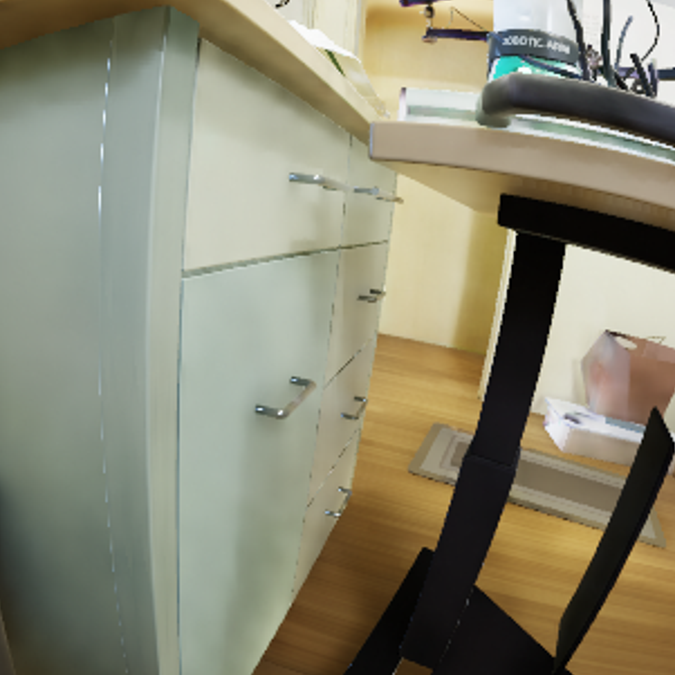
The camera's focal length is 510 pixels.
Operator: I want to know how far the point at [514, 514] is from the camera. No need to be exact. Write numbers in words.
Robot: Fifty-seven inches
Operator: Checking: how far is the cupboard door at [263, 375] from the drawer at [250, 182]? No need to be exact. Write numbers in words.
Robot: Seven inches
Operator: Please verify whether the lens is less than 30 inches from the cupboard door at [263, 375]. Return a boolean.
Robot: True
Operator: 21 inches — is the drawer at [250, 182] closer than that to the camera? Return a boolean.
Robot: True
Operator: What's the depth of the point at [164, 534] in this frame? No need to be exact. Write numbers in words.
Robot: Thirteen inches
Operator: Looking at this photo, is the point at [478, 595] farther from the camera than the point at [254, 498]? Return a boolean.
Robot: True
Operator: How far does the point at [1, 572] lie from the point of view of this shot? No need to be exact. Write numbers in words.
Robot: Sixteen inches
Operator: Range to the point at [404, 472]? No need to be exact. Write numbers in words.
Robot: Sixty-four inches
